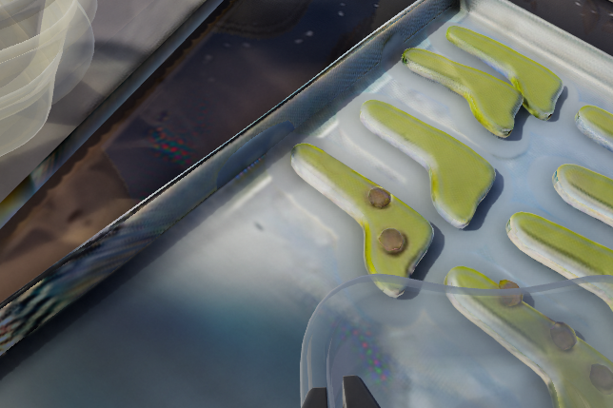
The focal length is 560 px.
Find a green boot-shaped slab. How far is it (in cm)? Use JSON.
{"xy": [524, 75], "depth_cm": 27.9}
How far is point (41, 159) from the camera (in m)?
0.205
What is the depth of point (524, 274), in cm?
21.1
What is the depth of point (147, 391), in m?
0.167
